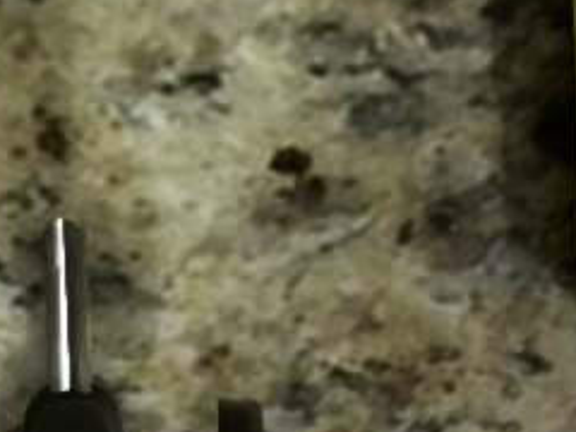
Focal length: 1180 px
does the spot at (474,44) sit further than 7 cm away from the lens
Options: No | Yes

Yes

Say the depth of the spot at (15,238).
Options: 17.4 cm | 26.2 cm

17.4 cm

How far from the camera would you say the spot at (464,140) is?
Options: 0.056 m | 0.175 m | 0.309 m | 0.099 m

0.175 m

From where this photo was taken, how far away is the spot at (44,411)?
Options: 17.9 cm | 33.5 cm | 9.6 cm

17.9 cm

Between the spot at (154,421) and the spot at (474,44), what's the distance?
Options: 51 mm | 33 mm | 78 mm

78 mm

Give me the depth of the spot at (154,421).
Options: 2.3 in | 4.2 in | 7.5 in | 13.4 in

7.5 in

